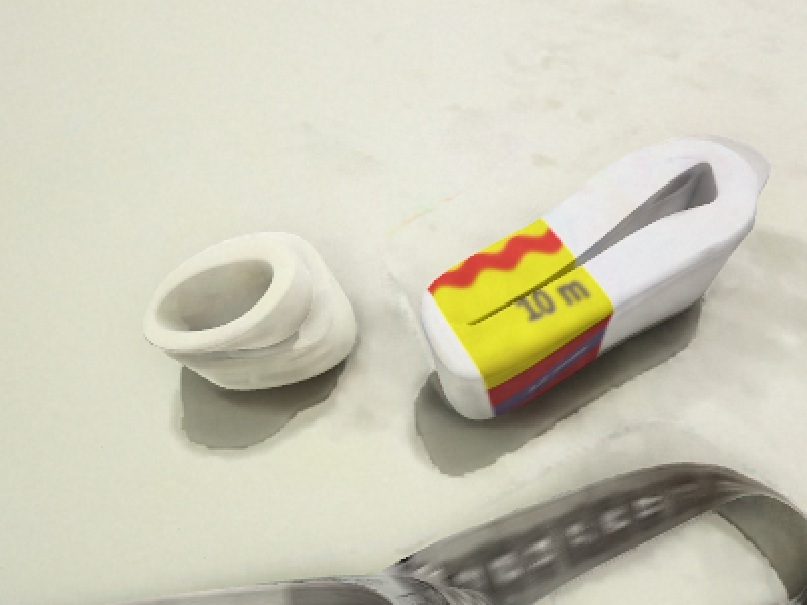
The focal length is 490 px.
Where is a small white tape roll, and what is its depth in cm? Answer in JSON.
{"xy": [281, 325], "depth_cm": 12.6}
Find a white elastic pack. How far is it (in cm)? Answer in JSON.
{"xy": [529, 305], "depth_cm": 11.6}
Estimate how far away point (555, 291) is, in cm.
11.7
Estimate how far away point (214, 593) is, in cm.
12.4
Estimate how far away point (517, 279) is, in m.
0.119
